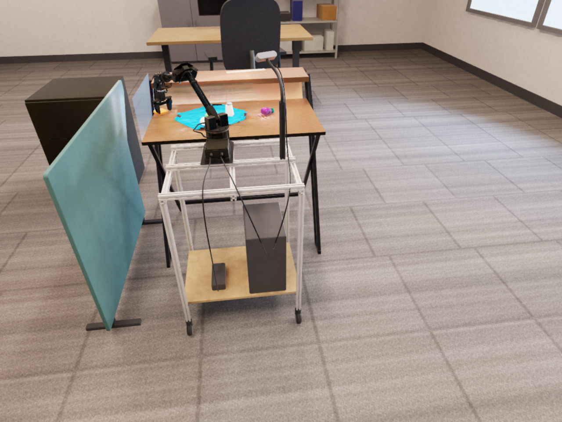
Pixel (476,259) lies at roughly 2.1m from the camera.
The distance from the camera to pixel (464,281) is 1.9m.
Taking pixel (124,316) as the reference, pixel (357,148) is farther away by 1.5m.
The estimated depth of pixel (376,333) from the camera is 1.7m.
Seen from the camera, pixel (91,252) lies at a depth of 1.5m.
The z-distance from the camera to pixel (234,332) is 1.7m.
